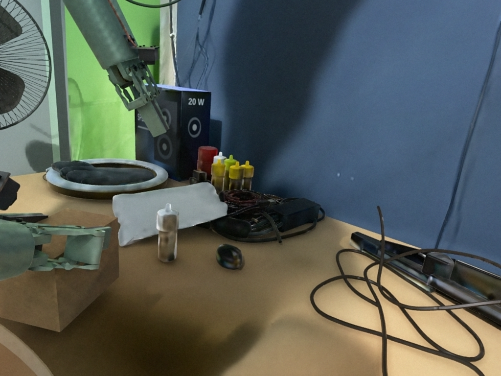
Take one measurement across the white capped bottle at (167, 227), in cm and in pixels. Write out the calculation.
Real size ~ 8.4 cm
Endpoints: (167, 203), (167, 261)
Size in the image = 261 - 203 = 58 px
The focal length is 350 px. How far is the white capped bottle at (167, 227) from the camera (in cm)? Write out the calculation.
Distance from the camera = focal length * real size / size in the image = 350 * 8.4 / 58 = 50.7 cm
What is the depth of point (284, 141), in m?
0.84
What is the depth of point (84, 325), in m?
0.36
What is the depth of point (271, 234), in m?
0.61
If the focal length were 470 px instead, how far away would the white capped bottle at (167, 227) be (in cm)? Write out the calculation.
Distance from the camera = focal length * real size / size in the image = 470 * 8.4 / 58 = 68.1 cm
